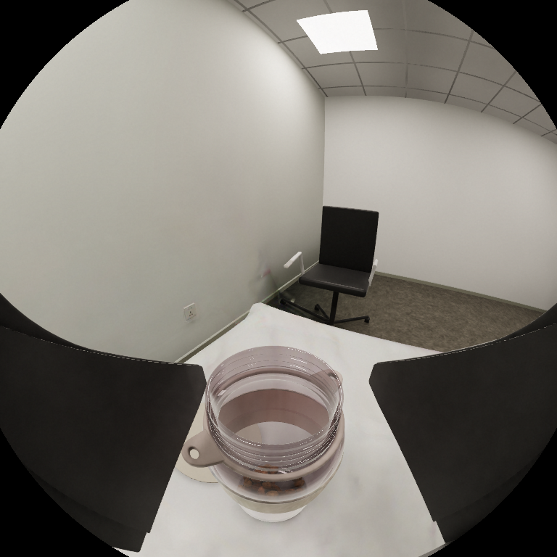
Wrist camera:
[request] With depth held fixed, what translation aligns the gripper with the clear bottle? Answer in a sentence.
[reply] The gripper is lined up with the clear bottle once it moves 1 centimeter to the left and 11 centimeters down.
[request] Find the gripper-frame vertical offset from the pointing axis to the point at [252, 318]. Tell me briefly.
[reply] The gripper should go 19 centimeters down.
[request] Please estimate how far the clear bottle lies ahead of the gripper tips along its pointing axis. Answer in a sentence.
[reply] Projected onto the approach axis, the distance from the fingertips to the clear bottle comes to 4 centimeters.
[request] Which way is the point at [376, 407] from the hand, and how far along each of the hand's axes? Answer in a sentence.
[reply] The move that takes the tool tip to the point at [376, 407], in its own frame, is 14 centimeters to the right, 20 centimeters down and 12 centimeters forward.
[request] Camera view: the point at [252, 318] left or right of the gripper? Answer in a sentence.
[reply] Relative to my fingers, the point at [252, 318] is on my left.
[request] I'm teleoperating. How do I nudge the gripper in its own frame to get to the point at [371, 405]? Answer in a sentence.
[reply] It's 14 centimeters to the right, 20 centimeters down and 12 centimeters forward in the gripper's frame.
